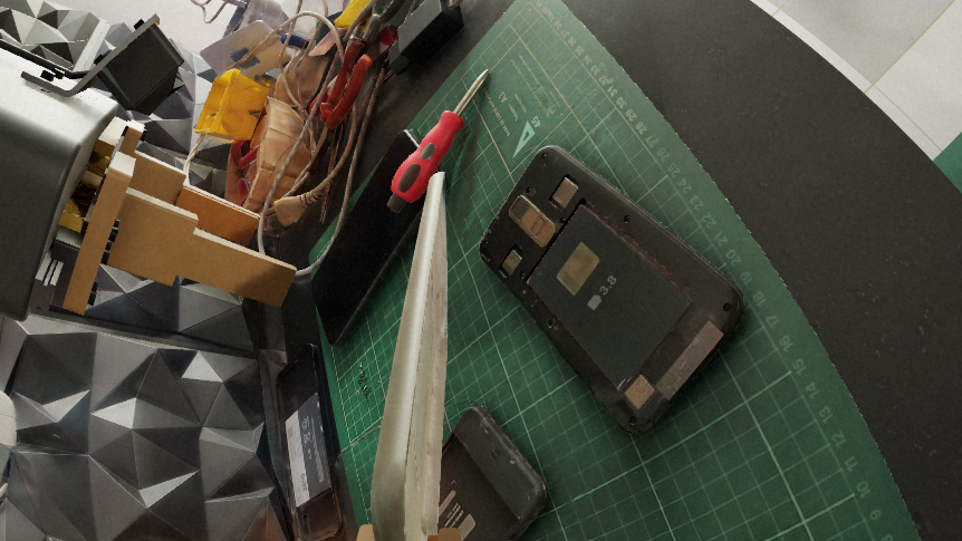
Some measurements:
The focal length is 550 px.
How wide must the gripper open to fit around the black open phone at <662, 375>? 72 millimetres.
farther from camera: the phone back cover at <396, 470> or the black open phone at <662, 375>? The black open phone.
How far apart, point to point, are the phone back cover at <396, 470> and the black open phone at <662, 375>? 153 millimetres.
